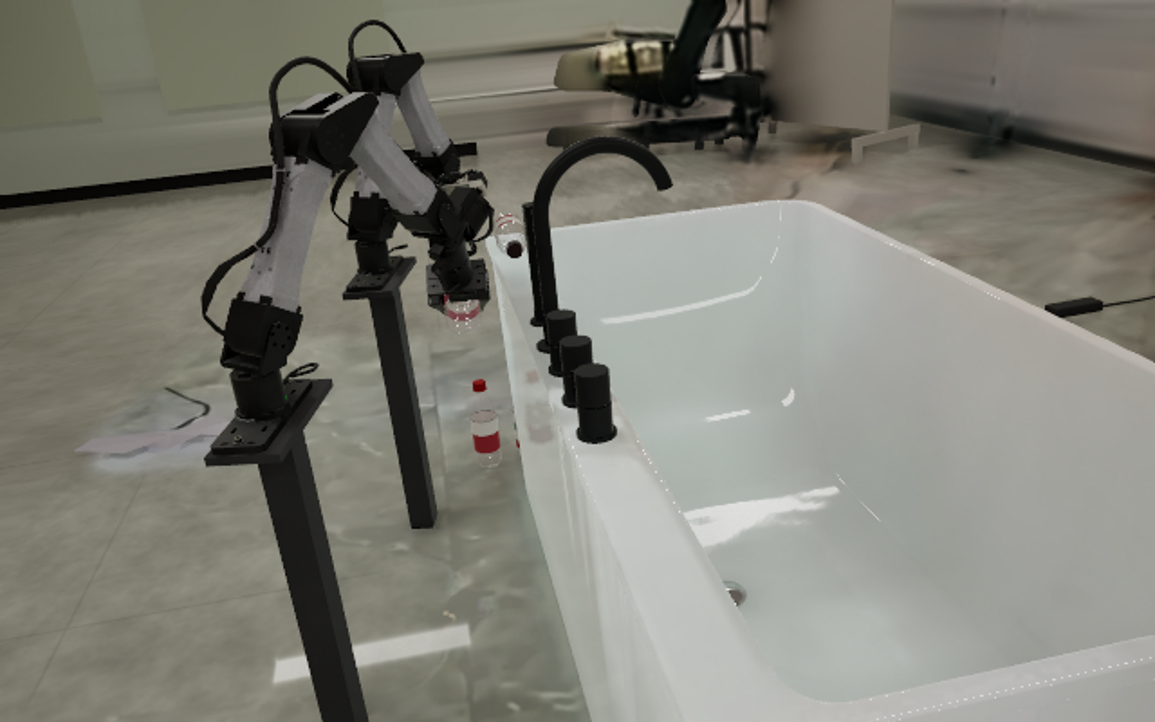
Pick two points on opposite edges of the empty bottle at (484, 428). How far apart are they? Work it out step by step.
Physical size ≈ 22.5 cm
Edges: (478, 379), (490, 467)
Size in pixels = √((490 - 478)² + (467 - 379)²) = 89 px
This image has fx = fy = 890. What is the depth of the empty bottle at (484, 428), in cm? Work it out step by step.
Distance = focal length · physical size / size in pixels = 890 · 22.5 / 89 = 225.0 cm
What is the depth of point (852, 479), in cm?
177.5
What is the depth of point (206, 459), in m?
1.090
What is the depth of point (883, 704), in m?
0.649
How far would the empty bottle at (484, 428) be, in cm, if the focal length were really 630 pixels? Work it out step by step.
Distance = focal length · physical size / size in pixels = 630 · 22.5 / 89 = 159.3 cm
